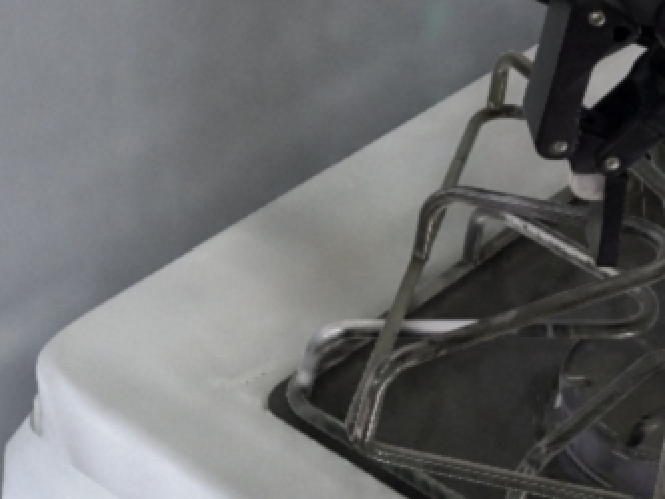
(1) Compute the depth of point (207, 43) in camera coordinates. Use centimeters.
Solution: around 84.6 centimetres
(2) More than 40 centimetres between the camera and point (331, 339)?
Solution: yes
(3) Camera-to-point (243, 483) range, in centimeters?
Solution: around 73.6 centimetres
(4) Find the depth of point (119, 301). Use centimeters.
Solution: around 81.2 centimetres
(5) If I'm looking through this camera, how far away is point (85, 163), in centimeters?
Solution: around 82.1 centimetres
(6) Give the depth of point (263, 173) relative to the camera. Use centimeters.
Solution: around 91.3 centimetres
